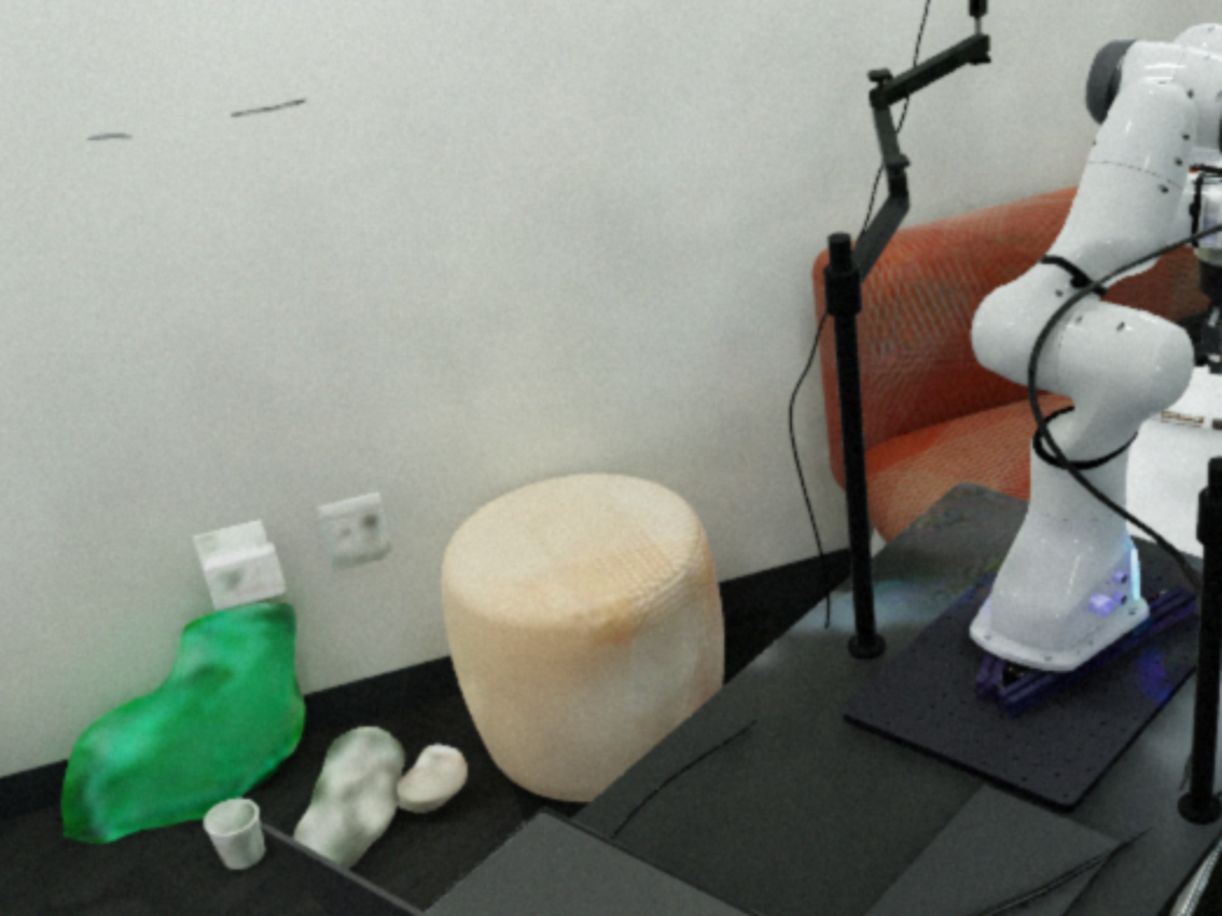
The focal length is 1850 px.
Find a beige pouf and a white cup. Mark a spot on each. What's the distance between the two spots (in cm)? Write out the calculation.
Beige pouf: at (582, 594), depth ≈ 297.7 cm
White cup: at (230, 837), depth ≈ 307.2 cm
Difference across the image ≈ 72.4 cm
Depth difference = 307.2 - 297.7 = 9.5 cm
Total distance = sqrt(difference across the image^2 + depth difference^2) = sqrt(72.4^2 + 9.5^2) = 73.0 cm
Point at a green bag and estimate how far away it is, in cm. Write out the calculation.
Location: (202, 732)
Edges: (89, 843), (296, 631)
Size in the image = sqrt((296 - 89)^2 + (843 - 631)^2) = 296 px
Physical size ≈ 51.2 cm
Depth = focal length * physical size / size in the image = 1850 * 51.2 / 296 = 320.0 cm
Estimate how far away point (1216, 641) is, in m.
1.81
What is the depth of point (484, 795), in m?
3.23
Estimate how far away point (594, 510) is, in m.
3.17
